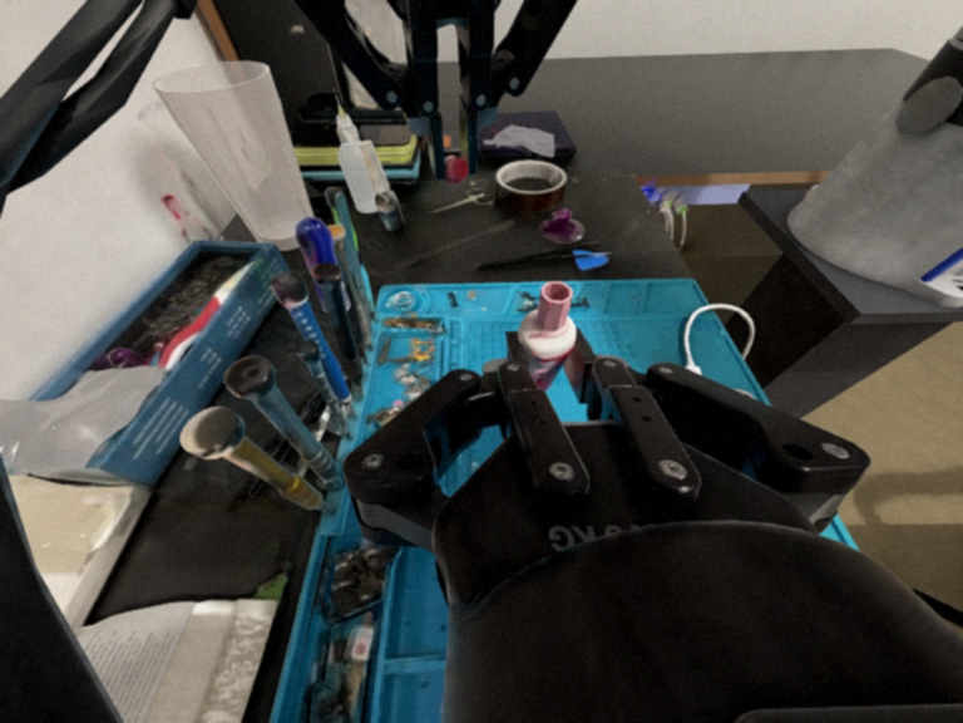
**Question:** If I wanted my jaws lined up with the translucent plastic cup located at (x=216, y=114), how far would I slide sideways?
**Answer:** 23.2 centimetres to the left

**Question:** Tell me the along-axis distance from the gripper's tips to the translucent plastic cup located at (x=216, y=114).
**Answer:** 15.7 centimetres

